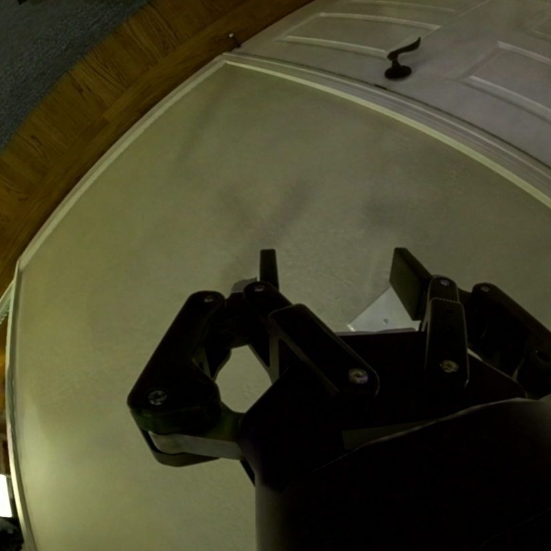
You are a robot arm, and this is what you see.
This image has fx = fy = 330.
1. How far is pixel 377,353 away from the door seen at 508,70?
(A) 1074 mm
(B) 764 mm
(B)
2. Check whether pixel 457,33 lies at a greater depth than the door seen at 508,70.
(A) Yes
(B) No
(A)
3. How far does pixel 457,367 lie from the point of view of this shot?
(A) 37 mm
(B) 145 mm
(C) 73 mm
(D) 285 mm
(C)
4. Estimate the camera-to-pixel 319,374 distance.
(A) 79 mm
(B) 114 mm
(A)
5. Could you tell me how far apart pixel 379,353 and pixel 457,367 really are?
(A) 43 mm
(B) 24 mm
(B)
